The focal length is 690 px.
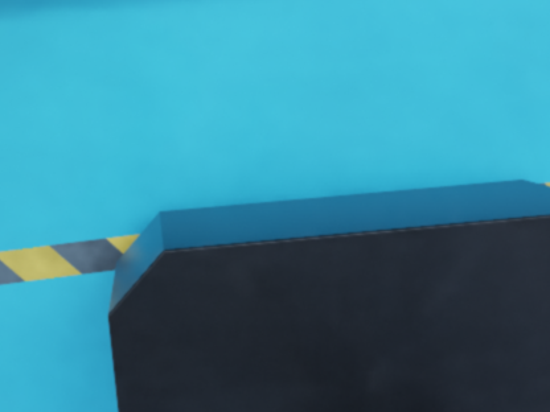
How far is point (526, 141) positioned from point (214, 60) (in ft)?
1.45

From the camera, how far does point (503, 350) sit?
0.76 meters

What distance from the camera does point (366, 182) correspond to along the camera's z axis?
95.2 centimetres

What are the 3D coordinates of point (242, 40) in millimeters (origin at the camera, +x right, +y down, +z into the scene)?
(-44, -213, 887)

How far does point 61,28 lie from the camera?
841mm

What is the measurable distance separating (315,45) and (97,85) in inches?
11.29

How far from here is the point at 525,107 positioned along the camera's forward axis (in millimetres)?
974

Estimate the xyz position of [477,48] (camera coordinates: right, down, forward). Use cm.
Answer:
(26.3, -20.8, 94.7)

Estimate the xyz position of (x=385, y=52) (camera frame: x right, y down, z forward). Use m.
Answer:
(0.141, -0.202, 0.924)

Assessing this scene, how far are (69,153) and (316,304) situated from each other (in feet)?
1.27

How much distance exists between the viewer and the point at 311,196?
3.086 ft

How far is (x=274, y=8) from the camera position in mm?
887

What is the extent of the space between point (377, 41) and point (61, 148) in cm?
43.5

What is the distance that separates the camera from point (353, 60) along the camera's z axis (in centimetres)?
91.8

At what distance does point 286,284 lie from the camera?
27.49 inches

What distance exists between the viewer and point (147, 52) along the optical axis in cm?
86.6

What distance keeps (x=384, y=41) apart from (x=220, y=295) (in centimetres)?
43.1

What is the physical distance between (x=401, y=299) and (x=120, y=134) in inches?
16.14
